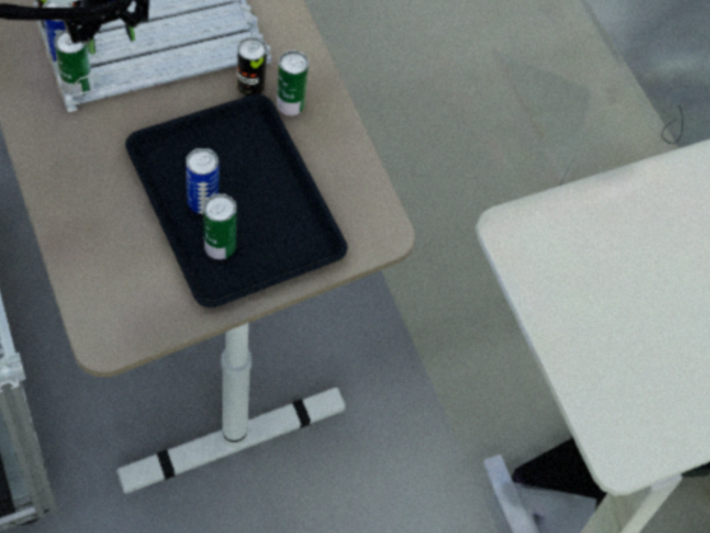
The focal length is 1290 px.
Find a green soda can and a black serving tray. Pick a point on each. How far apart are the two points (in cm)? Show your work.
Green soda can: at (226, 233), depth ≈ 213.3 cm
Black serving tray: at (280, 212), depth ≈ 227.8 cm
Difference in the image plane ≈ 6.7 cm
Depth difference = 227.8 - 213.3 = 14.5 cm
Total distance = √(difference in the image plane² + depth difference²) = √(6.7² + 14.5²) = 16.0 cm
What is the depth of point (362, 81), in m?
3.595
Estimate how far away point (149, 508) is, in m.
2.824
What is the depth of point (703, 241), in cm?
241.5
